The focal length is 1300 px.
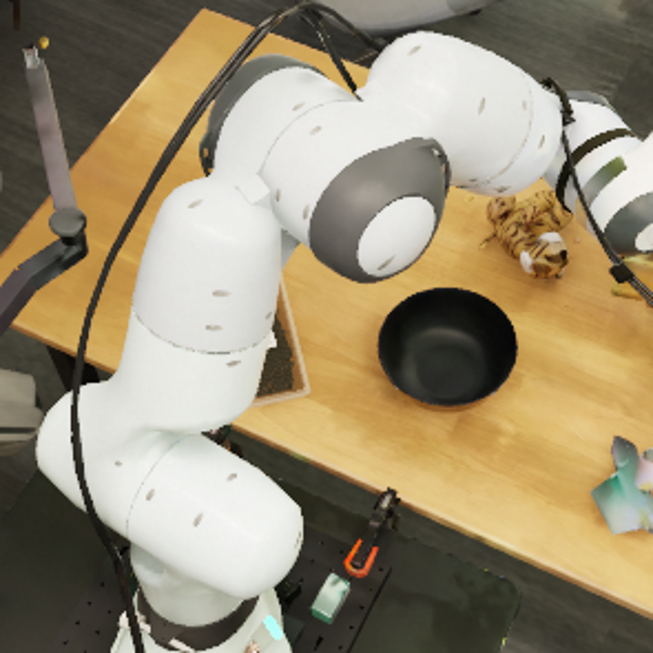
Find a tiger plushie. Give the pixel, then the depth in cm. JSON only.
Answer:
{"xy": [543, 235], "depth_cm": 166.6}

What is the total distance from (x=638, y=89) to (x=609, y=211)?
1.742 m

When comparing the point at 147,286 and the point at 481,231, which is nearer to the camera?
the point at 147,286

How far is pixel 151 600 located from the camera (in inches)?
49.35

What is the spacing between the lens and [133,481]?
1.089m

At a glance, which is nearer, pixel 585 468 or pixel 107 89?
pixel 585 468

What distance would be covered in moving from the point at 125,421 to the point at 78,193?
0.836m

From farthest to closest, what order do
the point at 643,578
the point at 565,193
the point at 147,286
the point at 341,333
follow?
the point at 341,333, the point at 643,578, the point at 565,193, the point at 147,286

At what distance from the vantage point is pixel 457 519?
1524 millimetres

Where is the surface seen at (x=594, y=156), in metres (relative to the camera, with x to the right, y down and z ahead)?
(0.257, -0.164, 1.242)

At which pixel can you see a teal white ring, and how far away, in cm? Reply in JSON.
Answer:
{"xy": [618, 510], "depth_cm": 150.2}

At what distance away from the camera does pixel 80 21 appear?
305.6 centimetres

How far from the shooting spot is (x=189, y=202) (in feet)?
3.130

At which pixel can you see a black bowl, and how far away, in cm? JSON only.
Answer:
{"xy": [463, 355], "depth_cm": 164.2}

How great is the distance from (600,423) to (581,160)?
0.445 meters

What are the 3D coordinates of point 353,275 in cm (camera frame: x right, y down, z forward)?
(1.9, -3.7, 94.8)

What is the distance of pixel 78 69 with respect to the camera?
2.973 meters

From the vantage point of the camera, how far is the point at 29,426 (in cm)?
162.0

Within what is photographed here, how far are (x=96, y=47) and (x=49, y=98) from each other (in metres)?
1.633

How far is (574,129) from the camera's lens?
1.262 metres
